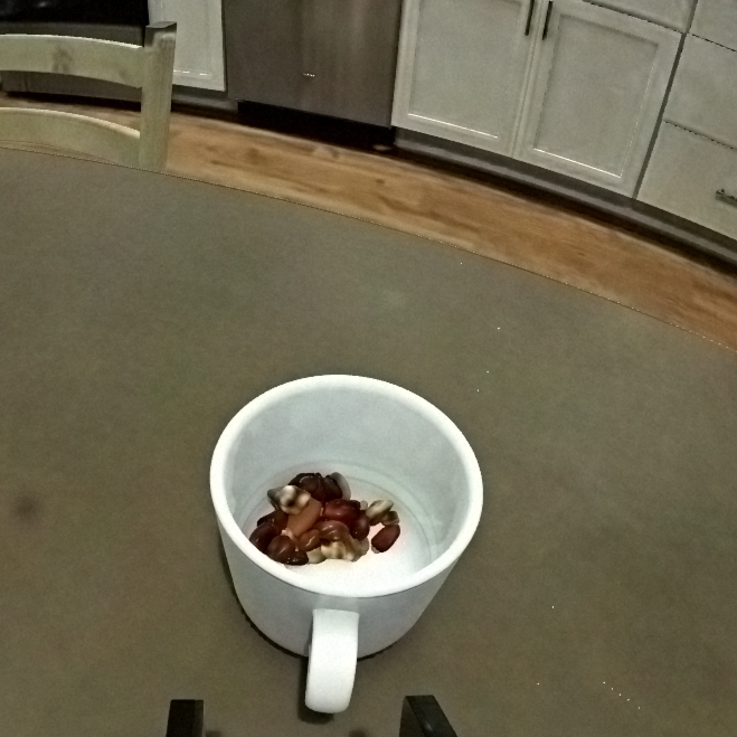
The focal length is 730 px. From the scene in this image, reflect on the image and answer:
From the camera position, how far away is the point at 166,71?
642 millimetres

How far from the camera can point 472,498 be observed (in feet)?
0.770

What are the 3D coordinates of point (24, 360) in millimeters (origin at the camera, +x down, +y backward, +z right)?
(-8, -358, -182)

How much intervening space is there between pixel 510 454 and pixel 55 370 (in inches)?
9.25

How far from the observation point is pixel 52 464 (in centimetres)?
31.1

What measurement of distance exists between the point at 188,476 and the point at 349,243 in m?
0.205

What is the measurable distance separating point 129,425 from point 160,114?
17.34 inches

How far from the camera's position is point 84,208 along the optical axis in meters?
0.468

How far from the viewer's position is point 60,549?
0.918 feet

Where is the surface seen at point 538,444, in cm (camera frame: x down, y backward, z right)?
(3.6, -35.6, 8.5)

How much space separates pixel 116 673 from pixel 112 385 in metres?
0.155

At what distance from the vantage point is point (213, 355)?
1.226ft

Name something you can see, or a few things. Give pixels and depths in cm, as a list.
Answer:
- chair [156, 102]: 65.3 cm
- white mug [360, 428]: 28.0 cm

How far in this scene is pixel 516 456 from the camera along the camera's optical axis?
0.348m

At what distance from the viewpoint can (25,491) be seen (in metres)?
0.298
